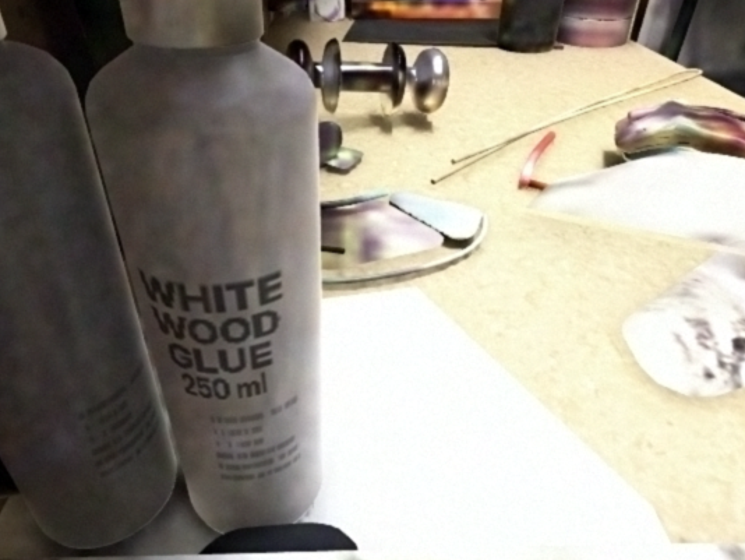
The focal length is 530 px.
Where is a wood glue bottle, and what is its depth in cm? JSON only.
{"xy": [162, 123], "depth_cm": 10.0}
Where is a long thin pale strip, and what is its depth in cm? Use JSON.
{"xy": [582, 111], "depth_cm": 53.2}
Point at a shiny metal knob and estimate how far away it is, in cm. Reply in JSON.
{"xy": [434, 73], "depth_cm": 47.8}
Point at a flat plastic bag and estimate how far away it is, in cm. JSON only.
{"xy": [717, 335], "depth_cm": 25.8}
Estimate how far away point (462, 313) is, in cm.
29.2
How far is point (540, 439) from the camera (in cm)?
22.4
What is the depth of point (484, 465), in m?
0.21
